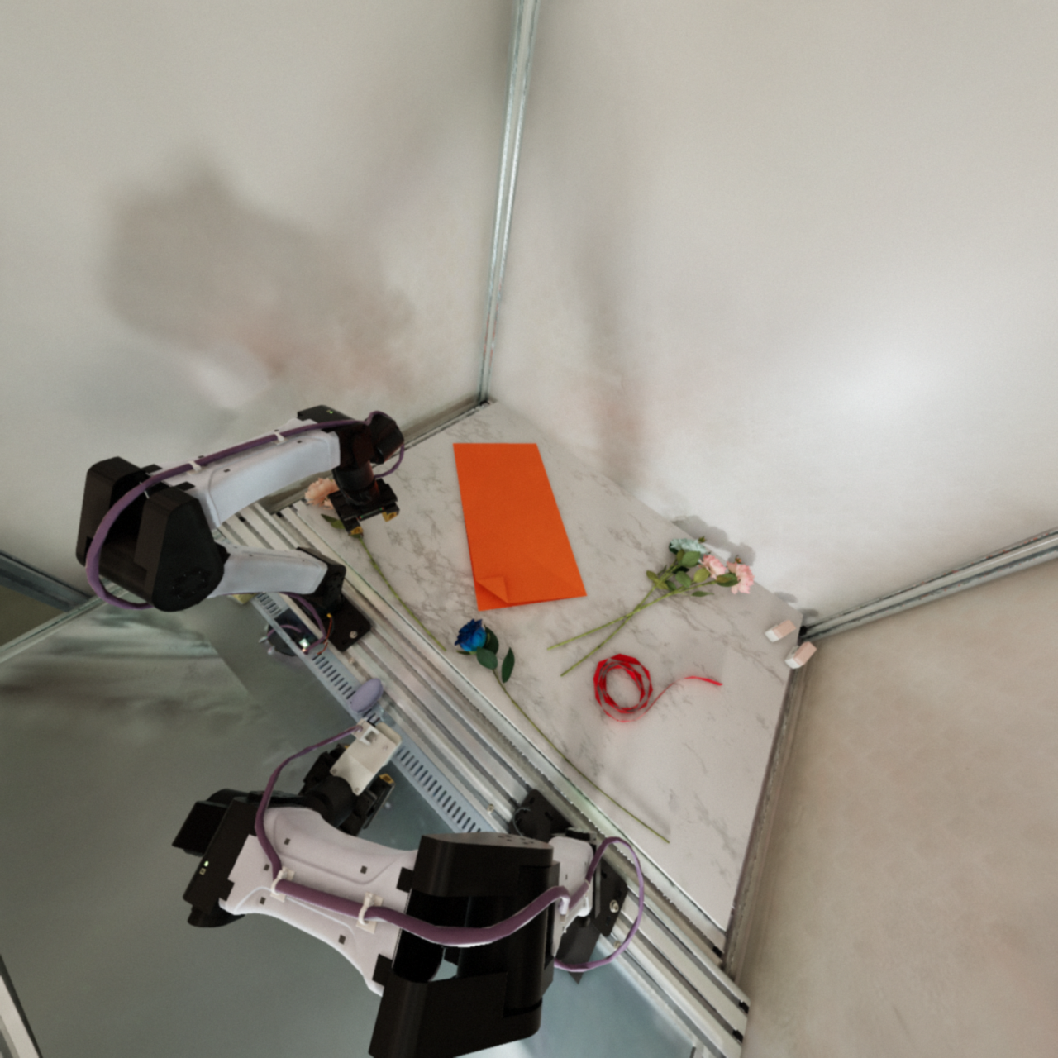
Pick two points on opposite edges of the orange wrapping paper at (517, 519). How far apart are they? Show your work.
True span ~ 26.1 cm
Edge pixels: (465, 527), (559, 513)
Span in the image = sqrt((559 - 465)**2 + (527 - 513)**2) = 95 px
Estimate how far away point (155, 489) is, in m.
0.33
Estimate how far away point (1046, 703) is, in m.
0.46
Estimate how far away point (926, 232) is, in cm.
47.7
